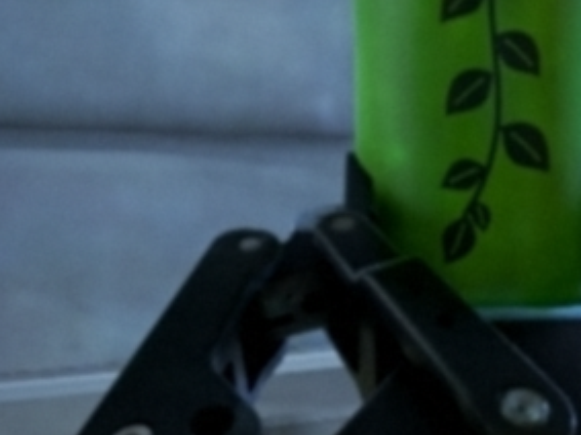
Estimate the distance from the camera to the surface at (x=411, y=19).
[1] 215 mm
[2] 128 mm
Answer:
2
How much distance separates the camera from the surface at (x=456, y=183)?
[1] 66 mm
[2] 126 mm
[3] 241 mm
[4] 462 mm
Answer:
2
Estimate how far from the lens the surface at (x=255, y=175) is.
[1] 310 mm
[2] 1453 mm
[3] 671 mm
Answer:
1
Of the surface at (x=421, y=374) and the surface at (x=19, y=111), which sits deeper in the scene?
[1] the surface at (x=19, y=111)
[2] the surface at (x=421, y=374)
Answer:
1
